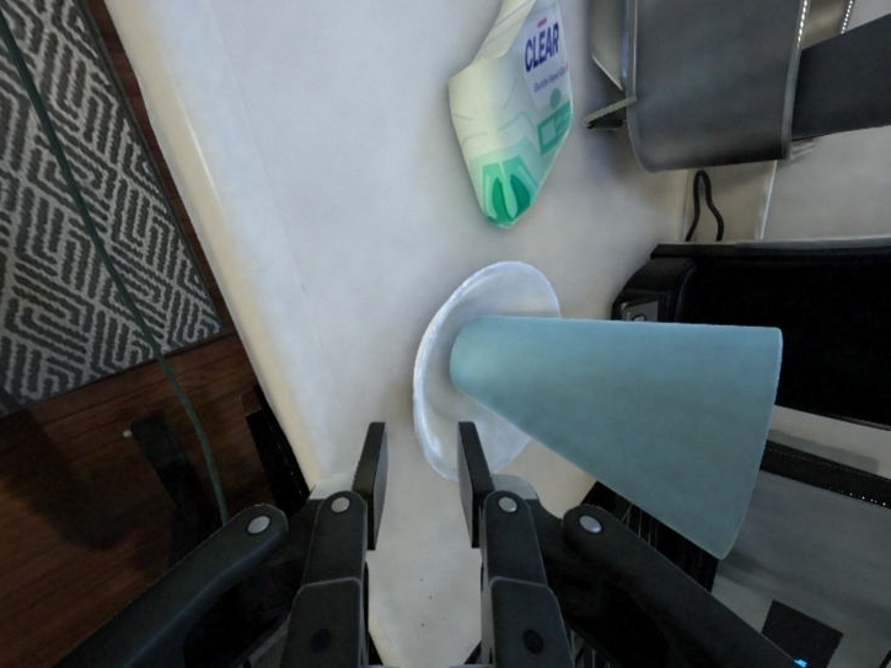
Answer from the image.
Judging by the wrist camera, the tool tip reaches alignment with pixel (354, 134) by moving up.
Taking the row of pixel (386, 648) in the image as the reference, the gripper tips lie above it.
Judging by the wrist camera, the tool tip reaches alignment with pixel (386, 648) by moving down.
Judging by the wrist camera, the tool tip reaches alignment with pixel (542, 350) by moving up.
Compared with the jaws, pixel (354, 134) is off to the left.
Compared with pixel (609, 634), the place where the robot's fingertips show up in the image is higher.
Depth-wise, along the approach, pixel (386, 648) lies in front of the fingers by 1.8 inches.
